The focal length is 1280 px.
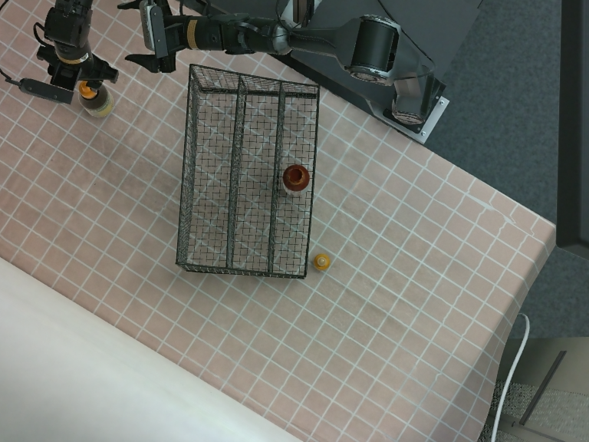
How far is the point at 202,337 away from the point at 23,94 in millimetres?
585

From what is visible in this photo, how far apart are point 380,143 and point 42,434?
5.241 ft

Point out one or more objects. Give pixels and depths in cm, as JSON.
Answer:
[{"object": "red seasoning bottle", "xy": [291, 179], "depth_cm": 228.8}, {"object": "black wire container", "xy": [208, 268], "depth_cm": 229.6}]

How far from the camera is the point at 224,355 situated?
2.435 metres

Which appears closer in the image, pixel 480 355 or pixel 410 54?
pixel 410 54

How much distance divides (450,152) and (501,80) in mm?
227

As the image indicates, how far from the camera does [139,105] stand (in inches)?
97.62

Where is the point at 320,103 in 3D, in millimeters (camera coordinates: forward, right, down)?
(2479, 51, -227)

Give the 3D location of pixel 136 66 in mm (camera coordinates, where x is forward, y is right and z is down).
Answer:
(2488, -307, -301)

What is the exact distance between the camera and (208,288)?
2447 mm

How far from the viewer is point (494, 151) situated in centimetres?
322.7

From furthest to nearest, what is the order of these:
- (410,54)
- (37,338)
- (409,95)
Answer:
1. (409,95)
2. (410,54)
3. (37,338)

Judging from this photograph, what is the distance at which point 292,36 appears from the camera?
2.100 m

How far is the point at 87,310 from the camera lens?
2.435 metres

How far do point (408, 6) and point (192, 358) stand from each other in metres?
0.792

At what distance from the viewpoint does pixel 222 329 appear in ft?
8.006

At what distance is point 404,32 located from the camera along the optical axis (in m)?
2.394

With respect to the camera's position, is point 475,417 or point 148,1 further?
point 475,417
